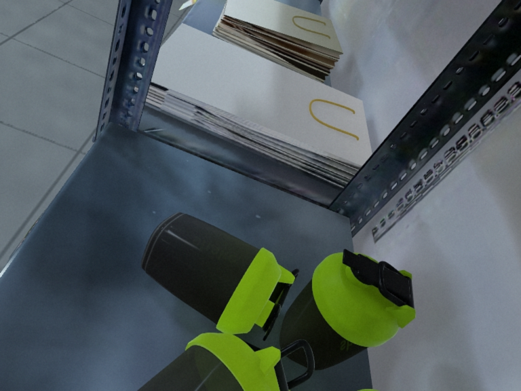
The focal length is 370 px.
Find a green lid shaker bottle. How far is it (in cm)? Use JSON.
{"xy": [195, 248], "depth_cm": 32.9}
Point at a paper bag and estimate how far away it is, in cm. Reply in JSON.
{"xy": [302, 66], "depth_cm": 85.7}
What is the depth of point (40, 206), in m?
1.336
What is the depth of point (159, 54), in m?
0.584
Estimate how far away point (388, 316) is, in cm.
30.3
